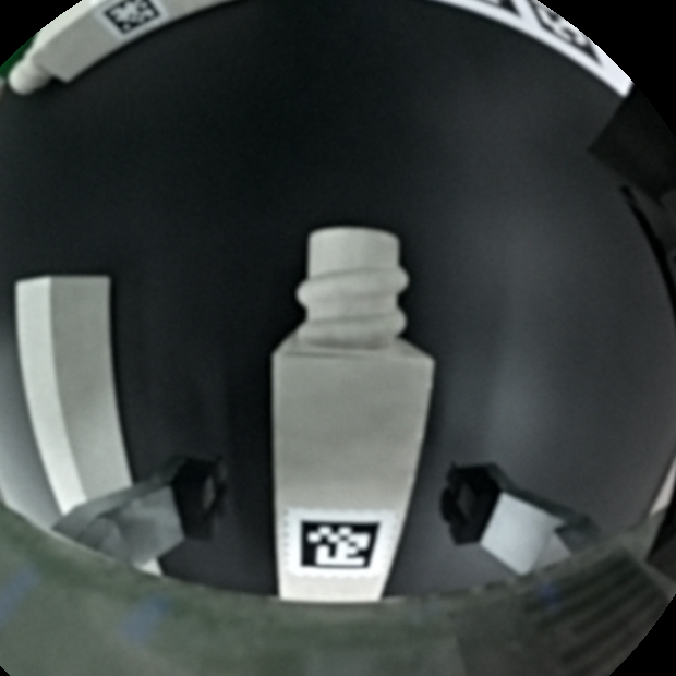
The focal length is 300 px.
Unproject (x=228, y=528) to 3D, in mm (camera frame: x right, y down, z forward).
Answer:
(-43, 77, 97)

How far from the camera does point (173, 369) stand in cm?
8.7

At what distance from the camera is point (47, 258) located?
0.08 meters

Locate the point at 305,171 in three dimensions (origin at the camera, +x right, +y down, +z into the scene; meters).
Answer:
(-0.009, -0.050, 0.080)

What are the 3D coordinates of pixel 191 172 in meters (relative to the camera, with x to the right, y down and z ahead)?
(-0.045, -0.055, 0.078)

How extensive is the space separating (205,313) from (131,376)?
0.04 m

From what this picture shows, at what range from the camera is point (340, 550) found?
62 mm

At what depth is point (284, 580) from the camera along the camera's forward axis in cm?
6.4

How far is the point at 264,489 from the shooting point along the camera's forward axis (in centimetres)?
9.4

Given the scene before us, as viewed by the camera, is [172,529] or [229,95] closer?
[172,529]

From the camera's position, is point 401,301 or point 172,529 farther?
point 401,301

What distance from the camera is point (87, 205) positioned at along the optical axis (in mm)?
76

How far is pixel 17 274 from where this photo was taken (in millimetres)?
77

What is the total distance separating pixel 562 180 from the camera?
0.08 meters

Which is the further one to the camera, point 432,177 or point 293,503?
point 432,177

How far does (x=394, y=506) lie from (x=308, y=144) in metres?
0.10

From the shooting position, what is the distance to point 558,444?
9.7 centimetres

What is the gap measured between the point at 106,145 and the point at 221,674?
14.6 cm

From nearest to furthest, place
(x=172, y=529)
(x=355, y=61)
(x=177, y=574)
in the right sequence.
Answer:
(x=172, y=529) < (x=355, y=61) < (x=177, y=574)

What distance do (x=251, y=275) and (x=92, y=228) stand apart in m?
0.07

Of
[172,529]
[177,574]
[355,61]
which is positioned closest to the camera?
[172,529]

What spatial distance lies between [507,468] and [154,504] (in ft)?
0.39

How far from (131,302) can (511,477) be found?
15.8cm
